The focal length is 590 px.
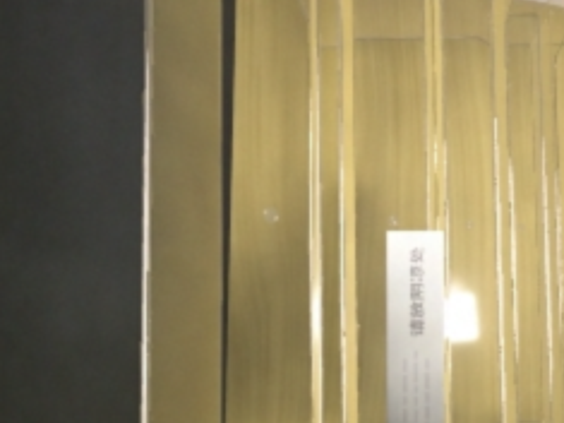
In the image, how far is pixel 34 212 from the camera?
0.259 meters

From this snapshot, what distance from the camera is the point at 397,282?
0.194 m

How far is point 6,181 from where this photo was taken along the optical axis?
0.746ft

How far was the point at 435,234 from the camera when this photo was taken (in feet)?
0.632

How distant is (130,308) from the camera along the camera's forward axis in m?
0.384
